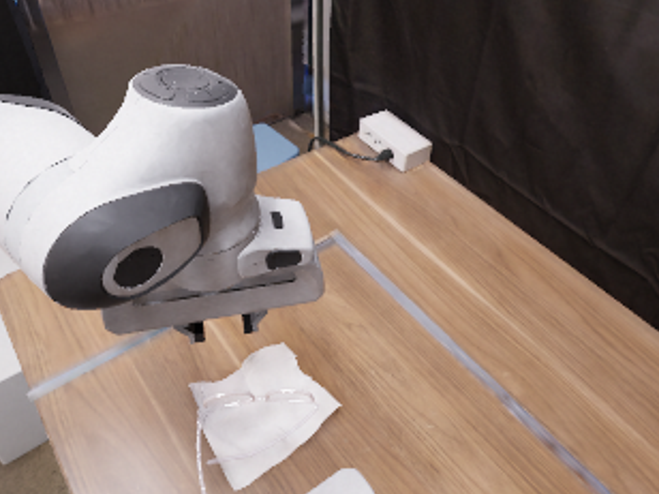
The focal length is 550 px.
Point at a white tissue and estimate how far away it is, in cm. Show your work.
Position in the image: (257, 424)
Opposite edges: (242, 363), (289, 453)
Size in pixels = √((289 − 242)² + (453 − 363)²) = 102 px
Real size ≈ 12.4 cm
Distance = focal length × real size ÷ size in pixels = 550 × 12.4 ÷ 102 = 66.9 cm
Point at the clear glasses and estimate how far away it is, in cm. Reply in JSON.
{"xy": [242, 396], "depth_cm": 67.1}
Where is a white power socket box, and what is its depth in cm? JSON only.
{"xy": [405, 142], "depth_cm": 105.4}
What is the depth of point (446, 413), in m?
0.70
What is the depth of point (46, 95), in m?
1.89
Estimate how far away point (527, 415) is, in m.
0.70
